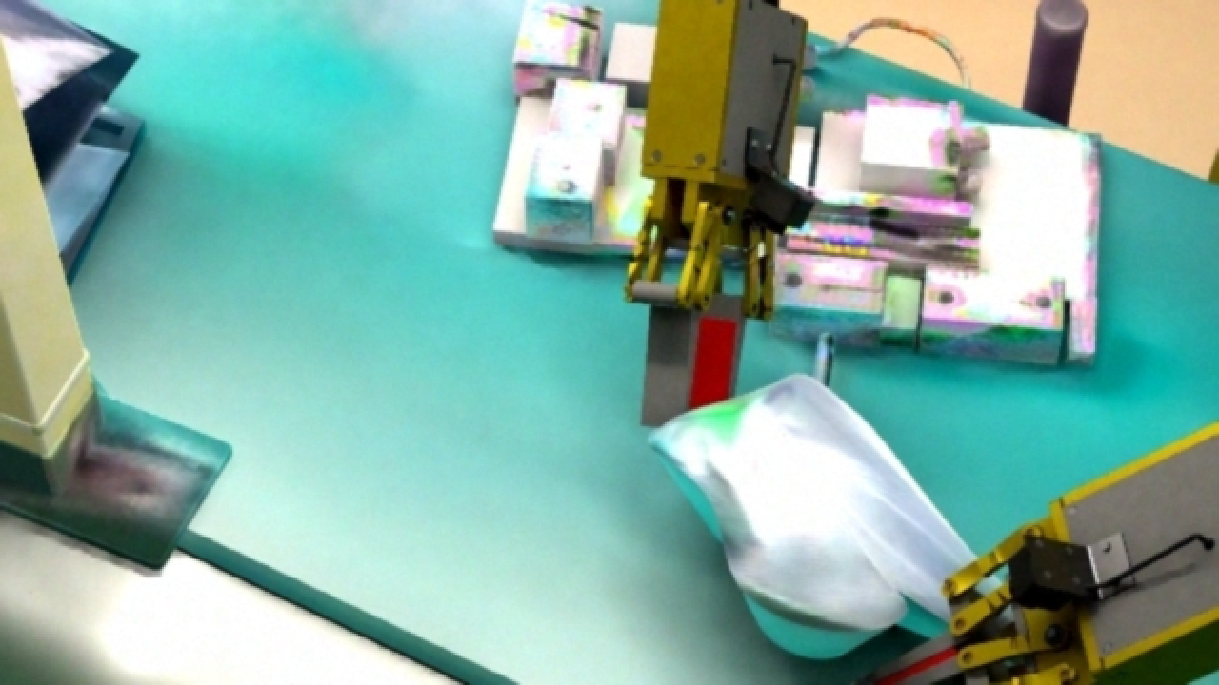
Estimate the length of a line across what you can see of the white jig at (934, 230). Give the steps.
Real size ~ 14.1 cm
Opposite edges: (931, 351), (939, 101)
Apparent size = sqrt((939 - 931)**2 + (351 - 101)**2) = 250 px
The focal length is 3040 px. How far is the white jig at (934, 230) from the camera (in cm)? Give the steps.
Depth = focal length * real size / apparent size = 3040 * 14.1 / 250 = 171.5 cm
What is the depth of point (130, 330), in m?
1.612
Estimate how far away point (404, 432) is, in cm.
157.3
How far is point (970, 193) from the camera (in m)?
1.629
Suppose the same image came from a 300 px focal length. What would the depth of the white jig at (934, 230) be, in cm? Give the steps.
Depth = focal length * real size / apparent size = 300 * 14.1 / 250 = 16.9 cm
